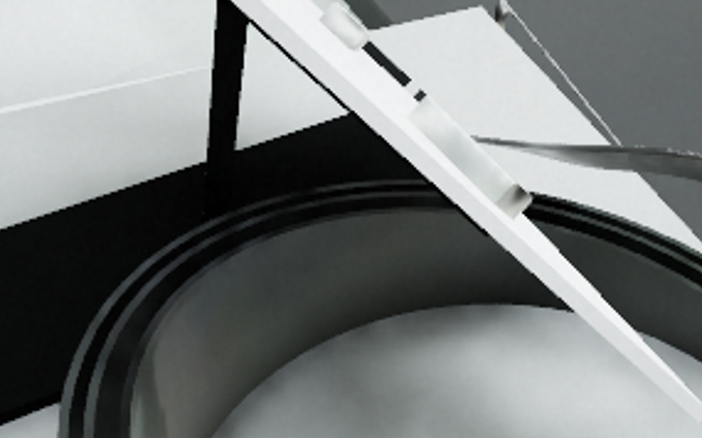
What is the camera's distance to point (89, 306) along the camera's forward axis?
0.43 metres

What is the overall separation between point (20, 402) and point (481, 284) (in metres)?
0.15

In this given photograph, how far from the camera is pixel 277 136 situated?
0.50 meters

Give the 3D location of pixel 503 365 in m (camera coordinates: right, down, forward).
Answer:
(0.050, 0.048, 0.411)

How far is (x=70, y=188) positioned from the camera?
1.576 ft

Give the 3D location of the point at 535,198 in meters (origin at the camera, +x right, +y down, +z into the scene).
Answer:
(0.061, -0.007, 0.418)

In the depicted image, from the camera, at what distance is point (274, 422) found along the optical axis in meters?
0.39

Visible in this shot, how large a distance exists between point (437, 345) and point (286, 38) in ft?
0.67

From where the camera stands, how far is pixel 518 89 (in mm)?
529

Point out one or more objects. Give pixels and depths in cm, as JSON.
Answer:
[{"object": "white board", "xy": [469, 171], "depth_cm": 28.7}]

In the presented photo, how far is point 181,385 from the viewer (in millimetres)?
356

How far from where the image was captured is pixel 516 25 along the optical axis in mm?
730

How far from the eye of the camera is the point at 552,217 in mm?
415
